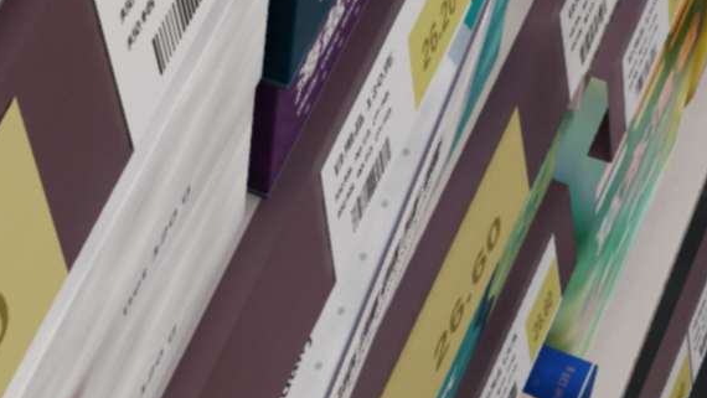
(1) The spot at (607, 274) is less than 60 centimeters from camera, true? True or false?
Solution: False
(2) Does the spot at (107, 341) or the spot at (337, 55) sit farther from the camera? Use a full sentence.
Solution: For the spot at (107, 341) versus the spot at (337, 55), the deeper object is the spot at (337, 55).
(3) Could you estimate how far the spot at (247, 94) is from the camera? I need it in centimetres. Use a full sentence.
Solution: From the lens, the spot at (247, 94) is about 74.6 centimeters away.
